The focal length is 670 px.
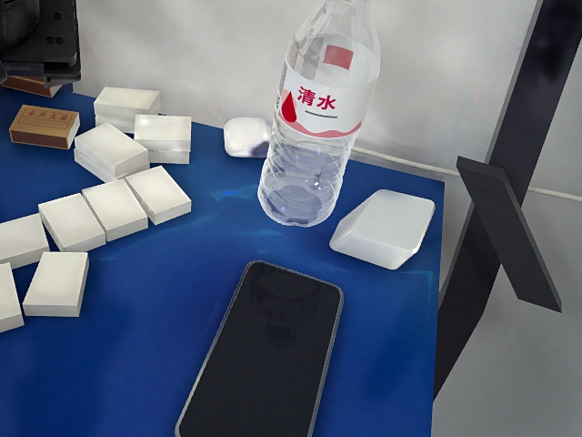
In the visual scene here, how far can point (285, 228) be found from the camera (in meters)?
0.56

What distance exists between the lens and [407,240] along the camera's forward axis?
1.770 ft

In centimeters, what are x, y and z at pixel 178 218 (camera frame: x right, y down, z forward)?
(-9.3, 0.0, 55.4)

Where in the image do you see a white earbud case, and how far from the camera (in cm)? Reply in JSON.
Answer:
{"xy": [243, 131], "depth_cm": 61.6}

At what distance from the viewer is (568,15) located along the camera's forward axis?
0.48m

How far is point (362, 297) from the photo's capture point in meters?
0.52

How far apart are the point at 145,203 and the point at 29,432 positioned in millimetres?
198

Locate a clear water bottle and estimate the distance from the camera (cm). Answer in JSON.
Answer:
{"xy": [304, 112], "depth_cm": 47.2}

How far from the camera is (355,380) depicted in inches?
18.46

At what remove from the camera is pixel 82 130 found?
0.61 meters

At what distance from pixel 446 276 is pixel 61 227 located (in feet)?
1.39

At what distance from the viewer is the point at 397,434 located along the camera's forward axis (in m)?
0.44

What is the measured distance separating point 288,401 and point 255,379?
27mm

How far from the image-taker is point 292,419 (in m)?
0.43

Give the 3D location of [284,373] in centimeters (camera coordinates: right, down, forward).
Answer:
(-0.5, 10.5, 45.3)

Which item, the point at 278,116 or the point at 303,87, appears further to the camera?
the point at 278,116

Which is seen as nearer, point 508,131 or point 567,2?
point 567,2

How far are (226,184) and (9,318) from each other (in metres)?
0.21

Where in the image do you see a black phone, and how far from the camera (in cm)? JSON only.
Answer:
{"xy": [269, 303], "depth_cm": 49.3}

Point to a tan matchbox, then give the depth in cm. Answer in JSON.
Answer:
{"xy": [52, 131], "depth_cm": 58.5}

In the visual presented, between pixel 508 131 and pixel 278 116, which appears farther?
pixel 508 131
